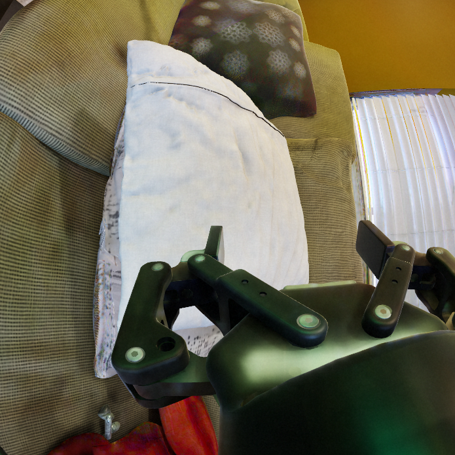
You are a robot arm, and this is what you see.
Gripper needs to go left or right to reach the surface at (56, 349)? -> Should be left.
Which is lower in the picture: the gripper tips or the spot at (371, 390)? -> In the picture, the spot at (371, 390) appears lower than the gripper tips.
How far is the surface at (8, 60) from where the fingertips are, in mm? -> Approximately 410 mm.
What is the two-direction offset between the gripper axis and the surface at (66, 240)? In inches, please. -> Move 12.1 in to the left and 3.7 in down.
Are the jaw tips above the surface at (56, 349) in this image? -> Yes.
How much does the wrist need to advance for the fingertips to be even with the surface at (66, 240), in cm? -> The surface at (66, 240) is 14.6 cm ahead.
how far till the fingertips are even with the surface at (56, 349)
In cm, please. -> Something like 3.1 cm.
